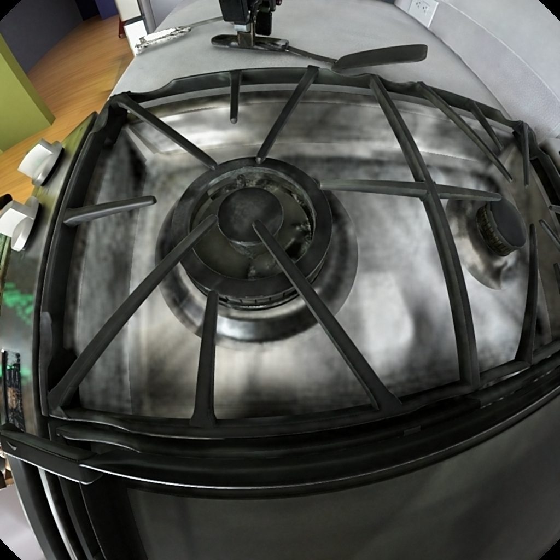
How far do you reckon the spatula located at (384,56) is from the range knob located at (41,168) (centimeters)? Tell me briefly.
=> The distance is about 38.0 cm.
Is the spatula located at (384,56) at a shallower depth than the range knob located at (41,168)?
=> No
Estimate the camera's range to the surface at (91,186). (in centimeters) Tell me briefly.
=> Close to 17.7 cm.
